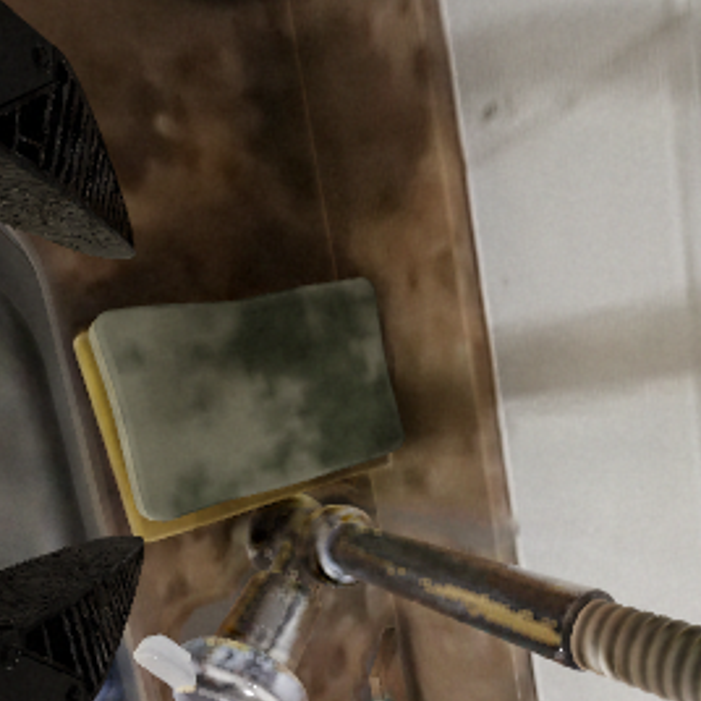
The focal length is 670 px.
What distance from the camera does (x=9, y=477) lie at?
36.2 centimetres

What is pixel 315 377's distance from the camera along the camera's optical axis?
0.851 feet

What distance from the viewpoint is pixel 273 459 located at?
0.246 meters

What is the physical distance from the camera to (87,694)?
13.8 centimetres

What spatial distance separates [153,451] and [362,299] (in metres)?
0.100

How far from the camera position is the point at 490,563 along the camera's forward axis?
0.164 m

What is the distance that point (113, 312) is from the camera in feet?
0.755

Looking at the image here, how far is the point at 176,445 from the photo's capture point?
0.756 ft

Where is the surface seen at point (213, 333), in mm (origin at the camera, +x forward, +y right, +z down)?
(244, -46, -1)

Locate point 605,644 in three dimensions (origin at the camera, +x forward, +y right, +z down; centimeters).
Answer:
(12.2, 5.2, 6.0)

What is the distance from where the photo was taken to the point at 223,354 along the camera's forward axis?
0.802 feet
